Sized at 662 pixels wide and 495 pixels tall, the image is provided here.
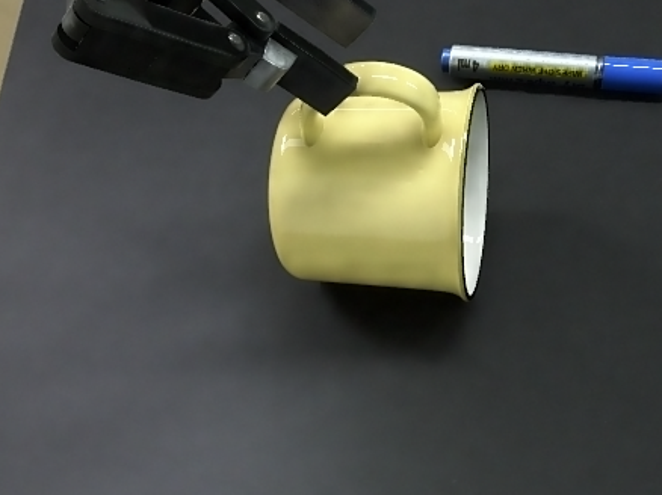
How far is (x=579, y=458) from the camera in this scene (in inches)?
16.03

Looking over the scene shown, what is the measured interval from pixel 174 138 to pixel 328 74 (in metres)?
0.202

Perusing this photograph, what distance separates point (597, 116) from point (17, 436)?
1.093 feet

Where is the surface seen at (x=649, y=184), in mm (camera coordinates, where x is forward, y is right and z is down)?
(498, 163, -32)

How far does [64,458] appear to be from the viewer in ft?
1.438

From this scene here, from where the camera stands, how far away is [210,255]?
0.501m

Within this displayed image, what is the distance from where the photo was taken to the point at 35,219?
53.1cm

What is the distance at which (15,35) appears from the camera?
633 millimetres

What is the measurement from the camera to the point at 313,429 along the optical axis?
43.2cm

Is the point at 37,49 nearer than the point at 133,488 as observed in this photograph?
No

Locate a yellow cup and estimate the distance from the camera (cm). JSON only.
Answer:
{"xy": [396, 196], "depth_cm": 40.8}

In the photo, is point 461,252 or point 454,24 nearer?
point 461,252

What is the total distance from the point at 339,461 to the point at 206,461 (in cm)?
5.7

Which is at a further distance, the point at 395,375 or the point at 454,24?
the point at 454,24

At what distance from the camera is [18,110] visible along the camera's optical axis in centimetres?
58.7

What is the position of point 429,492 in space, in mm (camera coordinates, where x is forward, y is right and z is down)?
(406, 41, 101)

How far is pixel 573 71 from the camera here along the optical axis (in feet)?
1.758

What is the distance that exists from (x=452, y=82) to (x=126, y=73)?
0.263 meters
